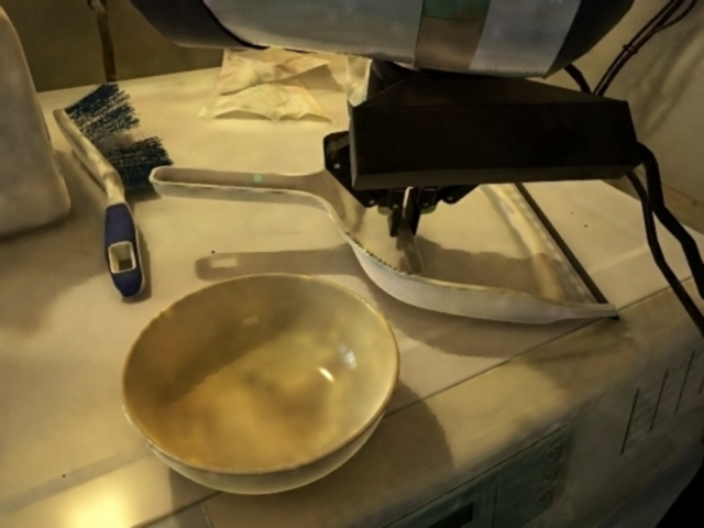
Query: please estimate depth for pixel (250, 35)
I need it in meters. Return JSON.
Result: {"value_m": 0.194}
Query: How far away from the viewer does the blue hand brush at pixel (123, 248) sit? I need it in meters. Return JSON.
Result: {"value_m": 0.430}
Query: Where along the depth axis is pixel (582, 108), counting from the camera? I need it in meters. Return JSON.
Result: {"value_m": 0.282}
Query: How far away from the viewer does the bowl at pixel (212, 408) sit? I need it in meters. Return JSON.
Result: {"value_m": 0.322}
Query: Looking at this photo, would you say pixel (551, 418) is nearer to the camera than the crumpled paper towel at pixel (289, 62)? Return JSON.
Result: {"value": true}
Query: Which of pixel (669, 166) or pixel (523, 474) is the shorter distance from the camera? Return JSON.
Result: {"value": "pixel (523, 474)"}
